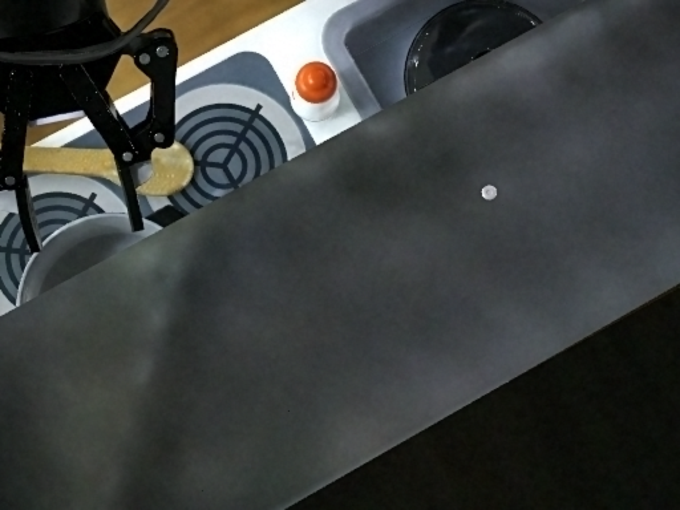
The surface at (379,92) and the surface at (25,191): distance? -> 0.5 m
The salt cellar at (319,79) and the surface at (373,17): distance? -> 0.1 m
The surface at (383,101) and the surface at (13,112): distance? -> 0.5 m
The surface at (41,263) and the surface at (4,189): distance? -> 0.3 m
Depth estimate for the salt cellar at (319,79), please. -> 1.2 m
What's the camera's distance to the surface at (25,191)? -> 1.0 m
